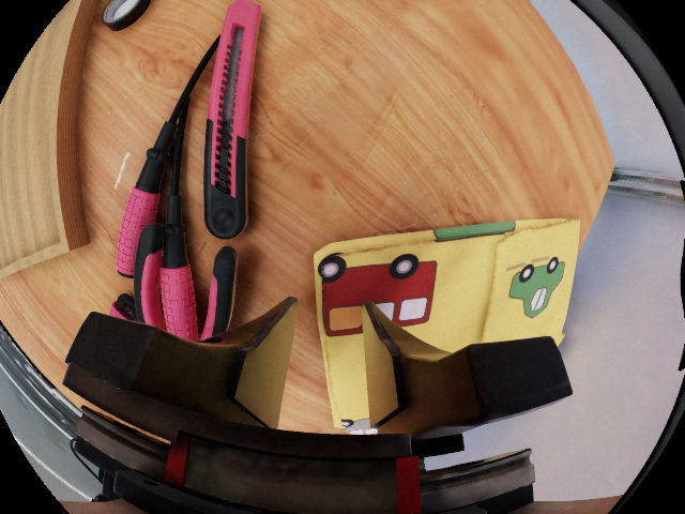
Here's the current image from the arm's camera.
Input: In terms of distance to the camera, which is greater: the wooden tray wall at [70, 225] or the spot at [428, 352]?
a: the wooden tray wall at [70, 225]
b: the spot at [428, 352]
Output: a: the wooden tray wall at [70, 225]
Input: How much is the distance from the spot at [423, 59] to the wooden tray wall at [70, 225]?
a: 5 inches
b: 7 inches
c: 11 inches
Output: c: 11 inches
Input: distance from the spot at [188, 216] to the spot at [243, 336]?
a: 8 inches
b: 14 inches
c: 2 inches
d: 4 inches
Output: d: 4 inches
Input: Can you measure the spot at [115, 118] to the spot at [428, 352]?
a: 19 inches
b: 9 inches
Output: b: 9 inches
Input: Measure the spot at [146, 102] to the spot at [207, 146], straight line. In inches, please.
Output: 3 inches
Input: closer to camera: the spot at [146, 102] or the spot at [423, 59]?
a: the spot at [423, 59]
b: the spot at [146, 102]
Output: b: the spot at [146, 102]
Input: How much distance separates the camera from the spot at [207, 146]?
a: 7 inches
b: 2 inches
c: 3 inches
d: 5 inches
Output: d: 5 inches
